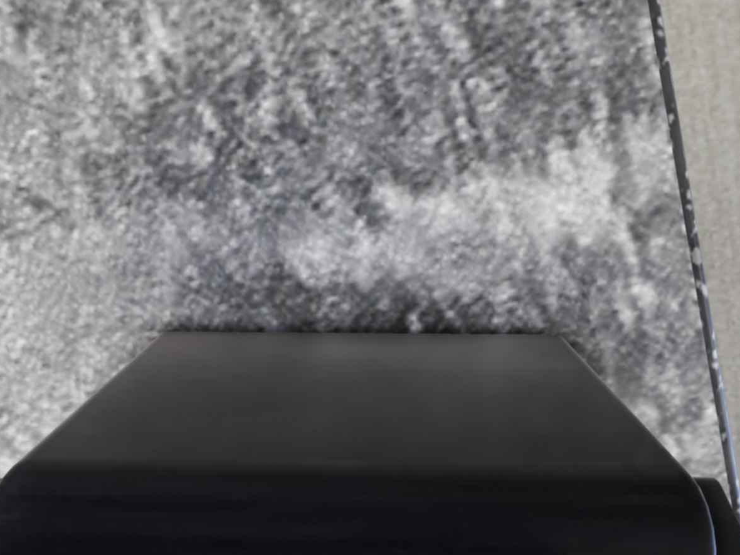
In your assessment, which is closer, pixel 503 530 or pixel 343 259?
pixel 503 530

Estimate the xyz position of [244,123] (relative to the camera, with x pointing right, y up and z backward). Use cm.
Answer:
(-2.1, 2.5, -11.8)

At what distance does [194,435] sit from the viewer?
81 millimetres

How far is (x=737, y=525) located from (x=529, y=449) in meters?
0.024

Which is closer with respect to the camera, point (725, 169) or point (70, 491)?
point (70, 491)

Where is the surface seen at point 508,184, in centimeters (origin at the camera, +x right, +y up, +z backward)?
(2.3, 1.6, -11.9)

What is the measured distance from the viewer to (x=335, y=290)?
12.3cm

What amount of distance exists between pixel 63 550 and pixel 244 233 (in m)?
0.064

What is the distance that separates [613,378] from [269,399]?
65 mm

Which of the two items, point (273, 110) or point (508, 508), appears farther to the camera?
point (273, 110)

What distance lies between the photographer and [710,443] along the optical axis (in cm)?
12.8

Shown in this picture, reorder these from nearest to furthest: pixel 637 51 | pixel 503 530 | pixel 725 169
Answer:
1. pixel 503 530
2. pixel 637 51
3. pixel 725 169

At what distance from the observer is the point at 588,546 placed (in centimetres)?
6.7

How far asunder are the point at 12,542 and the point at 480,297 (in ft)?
0.261

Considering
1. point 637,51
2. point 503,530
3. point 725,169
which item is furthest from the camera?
point 725,169

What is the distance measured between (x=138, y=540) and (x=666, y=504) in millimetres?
51

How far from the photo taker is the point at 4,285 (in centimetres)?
12.4

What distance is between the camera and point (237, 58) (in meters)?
0.116

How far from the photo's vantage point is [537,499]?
0.069m

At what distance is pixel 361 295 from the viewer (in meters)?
0.124

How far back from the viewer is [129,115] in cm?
11.8

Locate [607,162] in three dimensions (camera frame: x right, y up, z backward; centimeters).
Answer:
(4.0, 1.9, -11.9)

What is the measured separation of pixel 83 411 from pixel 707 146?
1.020m
